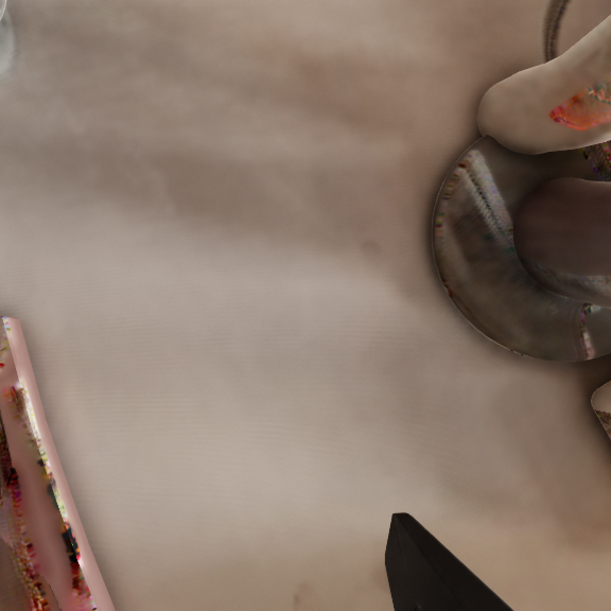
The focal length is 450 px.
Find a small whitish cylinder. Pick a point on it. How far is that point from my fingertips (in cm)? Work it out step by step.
Where the fingertips would meet: pixel (186, 535), depth: about 9.1 cm
Small whitish cylinder: pixel (594, 72), depth: about 11.4 cm
Forward = object depth - fingertip depth = 11.4 - 9.1 = 2.3 cm
Right of the fingertips: about 10.0 cm
Down from the fingertips: about -10.4 cm
Distance = sqrt(forward^2 + right^2 + down^2) = sqrt(2.3^2 + 10.0^2 + (-10.4)^2) = 14.6 cm
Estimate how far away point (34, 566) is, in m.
0.140
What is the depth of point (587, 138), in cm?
12.9
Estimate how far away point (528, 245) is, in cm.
14.6
